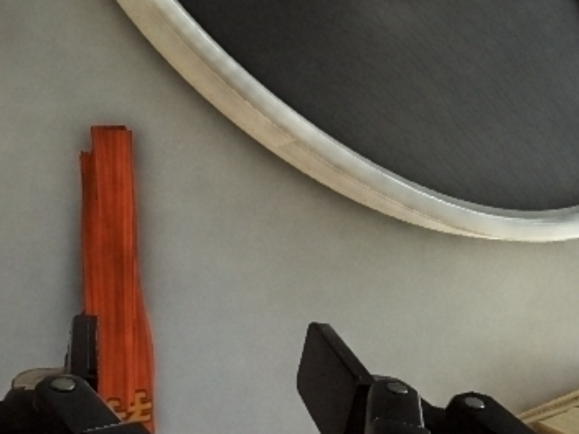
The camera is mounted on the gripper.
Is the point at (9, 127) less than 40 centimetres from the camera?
yes

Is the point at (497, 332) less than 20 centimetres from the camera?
no

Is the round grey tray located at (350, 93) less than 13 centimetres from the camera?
no

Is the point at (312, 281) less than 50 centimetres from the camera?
yes

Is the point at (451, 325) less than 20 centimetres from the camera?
no

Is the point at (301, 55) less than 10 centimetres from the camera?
no

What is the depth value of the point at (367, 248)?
28.6 centimetres

